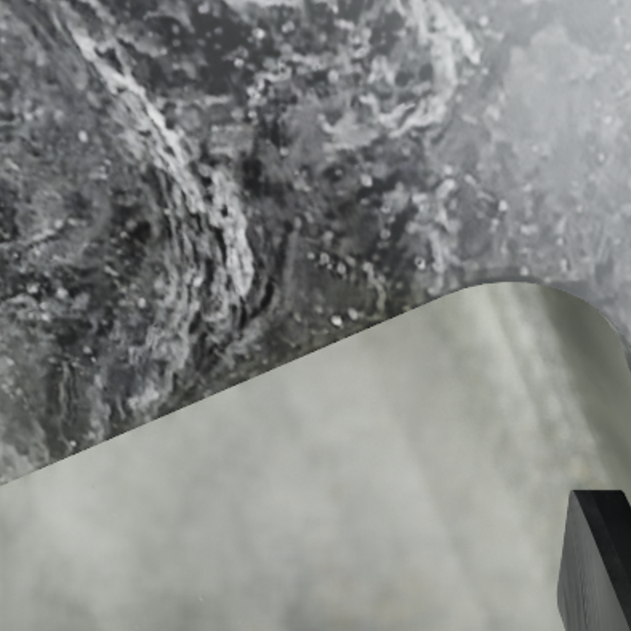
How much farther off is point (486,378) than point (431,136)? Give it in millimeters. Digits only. 178
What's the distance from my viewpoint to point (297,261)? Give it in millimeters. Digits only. 224
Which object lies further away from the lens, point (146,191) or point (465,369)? point (465,369)
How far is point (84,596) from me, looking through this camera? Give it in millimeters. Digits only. 422
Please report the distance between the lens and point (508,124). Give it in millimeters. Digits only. 215
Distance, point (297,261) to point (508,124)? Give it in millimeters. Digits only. 64
